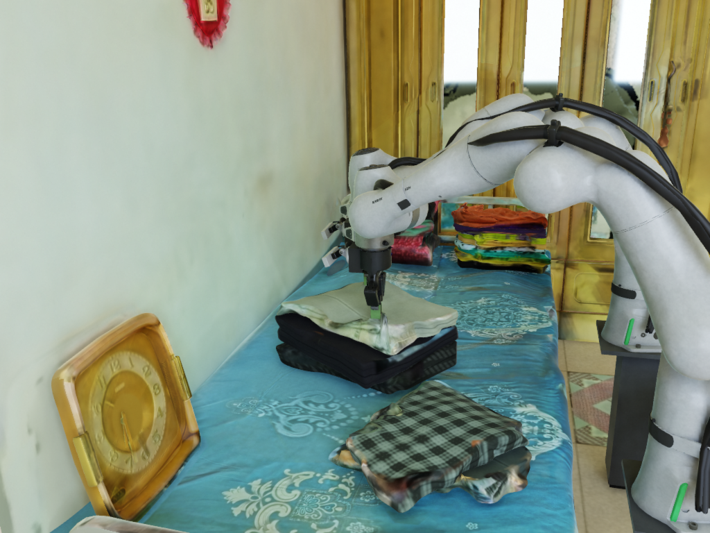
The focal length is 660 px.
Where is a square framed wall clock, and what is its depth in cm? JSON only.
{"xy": [144, 388], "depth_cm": 122.3}
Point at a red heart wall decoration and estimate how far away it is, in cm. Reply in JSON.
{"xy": [216, 19], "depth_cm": 156.2}
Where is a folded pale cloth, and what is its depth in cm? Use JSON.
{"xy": [329, 310], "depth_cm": 163.2}
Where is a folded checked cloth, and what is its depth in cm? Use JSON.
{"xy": [446, 436], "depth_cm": 126.7}
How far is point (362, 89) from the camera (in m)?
2.69
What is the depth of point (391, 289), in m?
1.75
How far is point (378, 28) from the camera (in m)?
2.60
